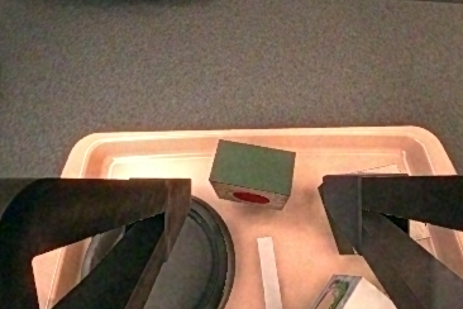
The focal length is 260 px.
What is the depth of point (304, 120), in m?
0.17
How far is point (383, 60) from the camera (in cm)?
19.1
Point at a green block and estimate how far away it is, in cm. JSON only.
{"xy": [267, 189], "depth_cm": 11.2}
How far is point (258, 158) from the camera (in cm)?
11.8
